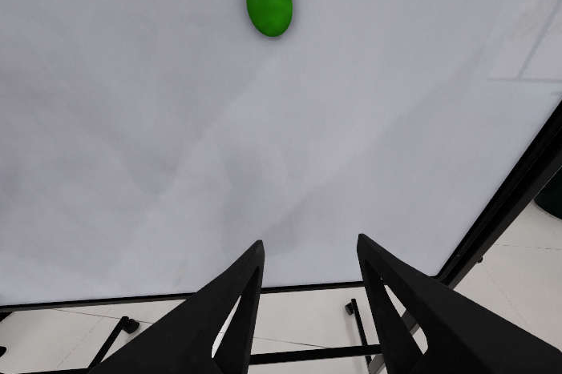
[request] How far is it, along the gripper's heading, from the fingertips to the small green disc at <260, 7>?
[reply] ~8.1 centimeters
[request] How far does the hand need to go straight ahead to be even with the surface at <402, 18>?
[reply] ~9.4 centimeters
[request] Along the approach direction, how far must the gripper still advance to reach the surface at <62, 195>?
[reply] ~9.5 centimeters
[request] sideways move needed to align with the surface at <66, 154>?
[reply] 22.8 centimeters to the left
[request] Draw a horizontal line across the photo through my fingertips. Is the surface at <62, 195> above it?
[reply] yes
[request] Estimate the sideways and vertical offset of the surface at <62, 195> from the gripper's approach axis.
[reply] 26.5 centimeters to the left; 1.6 centimeters down
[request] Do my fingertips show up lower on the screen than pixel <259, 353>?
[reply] no
